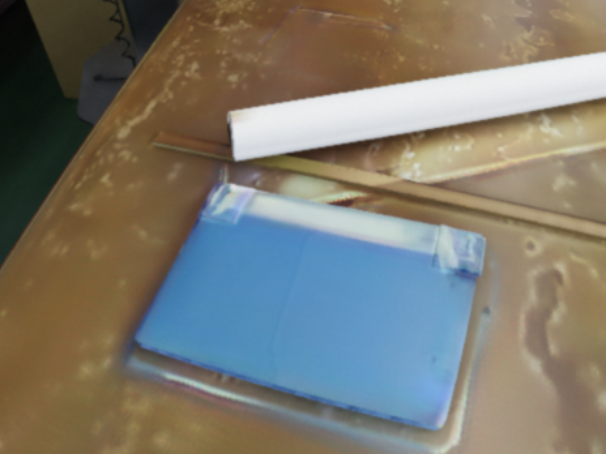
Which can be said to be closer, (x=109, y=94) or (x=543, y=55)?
(x=543, y=55)

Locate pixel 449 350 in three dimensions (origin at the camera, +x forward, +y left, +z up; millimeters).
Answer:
(544, -138, -114)

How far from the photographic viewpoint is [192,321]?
0.58 meters

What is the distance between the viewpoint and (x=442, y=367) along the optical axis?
0.53 metres

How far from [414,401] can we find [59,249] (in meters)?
0.43

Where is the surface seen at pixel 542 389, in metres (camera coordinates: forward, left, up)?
(0.525, -0.227, -0.151)

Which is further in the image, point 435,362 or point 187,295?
point 187,295

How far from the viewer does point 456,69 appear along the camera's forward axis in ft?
2.75

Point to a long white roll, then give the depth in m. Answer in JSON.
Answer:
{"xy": [384, 112], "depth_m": 0.703}

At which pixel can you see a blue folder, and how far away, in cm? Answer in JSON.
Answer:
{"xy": [304, 304], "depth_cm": 58.5}

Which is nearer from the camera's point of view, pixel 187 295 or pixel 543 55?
pixel 187 295

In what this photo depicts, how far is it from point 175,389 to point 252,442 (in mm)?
92

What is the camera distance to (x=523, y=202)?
0.67m

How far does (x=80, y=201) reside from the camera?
71.4 centimetres

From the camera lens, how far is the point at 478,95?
2.337 feet

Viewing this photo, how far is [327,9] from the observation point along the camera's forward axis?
3.185ft

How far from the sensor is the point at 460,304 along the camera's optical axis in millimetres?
572

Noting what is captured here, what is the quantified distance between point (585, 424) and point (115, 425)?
0.43m

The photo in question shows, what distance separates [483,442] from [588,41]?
677 mm
